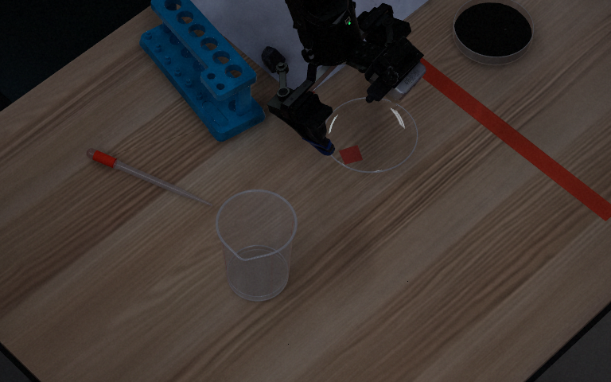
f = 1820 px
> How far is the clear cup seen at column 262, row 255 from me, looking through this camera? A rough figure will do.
1.7 meters.
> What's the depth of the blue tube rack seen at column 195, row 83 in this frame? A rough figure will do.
1.9 meters.
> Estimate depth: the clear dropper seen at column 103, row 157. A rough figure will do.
1.9 meters.
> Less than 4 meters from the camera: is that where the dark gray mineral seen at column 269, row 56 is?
Yes.
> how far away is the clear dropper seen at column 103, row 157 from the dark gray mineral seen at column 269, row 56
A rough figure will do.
0.2 meters.
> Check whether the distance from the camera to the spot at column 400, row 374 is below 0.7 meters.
No.
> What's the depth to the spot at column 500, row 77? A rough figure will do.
1.9 meters.
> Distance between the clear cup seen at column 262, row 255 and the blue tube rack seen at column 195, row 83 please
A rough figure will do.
0.3 meters.
